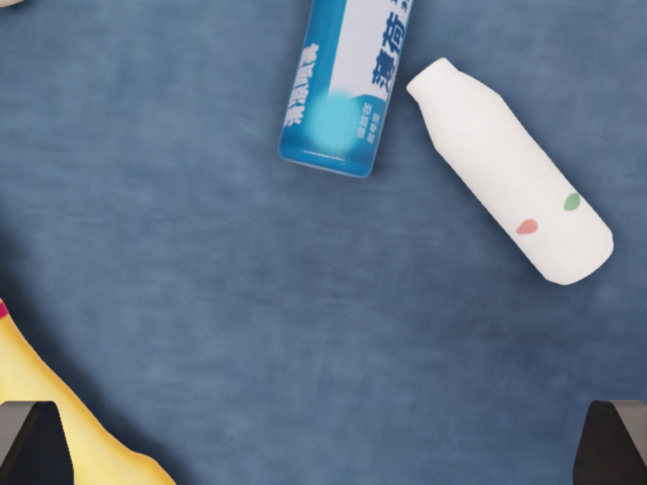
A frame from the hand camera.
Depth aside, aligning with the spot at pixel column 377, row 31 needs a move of two centimetres to the right and two centimetres up.
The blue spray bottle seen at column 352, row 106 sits nineteen centimetres from the gripper's fingertips.
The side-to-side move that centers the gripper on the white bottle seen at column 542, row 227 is ten centimetres to the right.
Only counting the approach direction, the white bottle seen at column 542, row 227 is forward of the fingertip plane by eighteen centimetres.
